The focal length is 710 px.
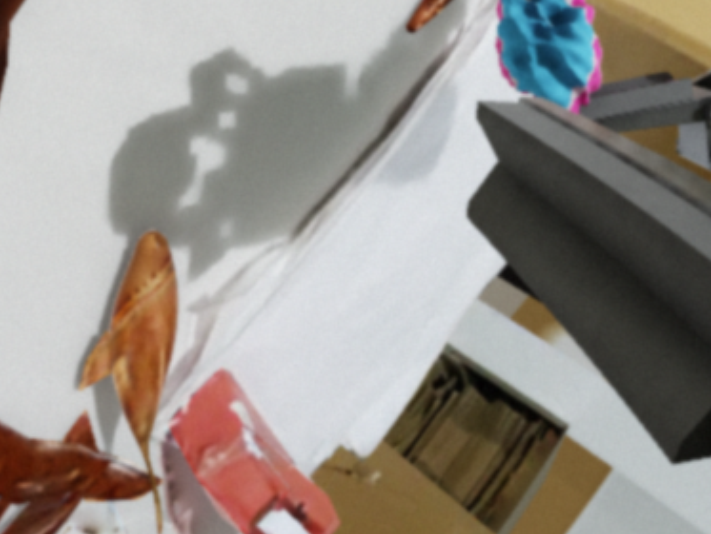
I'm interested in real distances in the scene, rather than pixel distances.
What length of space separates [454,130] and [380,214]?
4.26 inches

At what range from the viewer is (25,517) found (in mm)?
403

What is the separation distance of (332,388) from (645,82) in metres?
0.48

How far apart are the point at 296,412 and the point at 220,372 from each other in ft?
0.51

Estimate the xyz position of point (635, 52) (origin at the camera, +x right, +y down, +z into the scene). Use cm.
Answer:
(30.9, -23.0, 71.4)

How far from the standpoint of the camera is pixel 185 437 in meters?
0.50

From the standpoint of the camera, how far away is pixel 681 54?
0.68 meters

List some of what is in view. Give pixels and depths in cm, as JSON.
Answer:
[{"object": "red tape dispenser", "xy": [206, 428], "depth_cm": 50.4}, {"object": "small brown wooden shark", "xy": [155, 296], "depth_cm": 38.2}]

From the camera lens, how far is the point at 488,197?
109 mm

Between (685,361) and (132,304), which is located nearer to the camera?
(685,361)

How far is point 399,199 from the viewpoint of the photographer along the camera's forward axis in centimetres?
58.9

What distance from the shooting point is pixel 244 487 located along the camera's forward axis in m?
0.51

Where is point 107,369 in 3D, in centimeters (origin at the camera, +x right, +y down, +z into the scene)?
(-14.6, 6.0, 40.1)

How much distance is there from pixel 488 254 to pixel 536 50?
60.5cm

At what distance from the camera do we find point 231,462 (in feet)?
1.68

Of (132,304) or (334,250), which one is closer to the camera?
(132,304)

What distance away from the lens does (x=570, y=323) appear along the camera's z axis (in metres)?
0.08
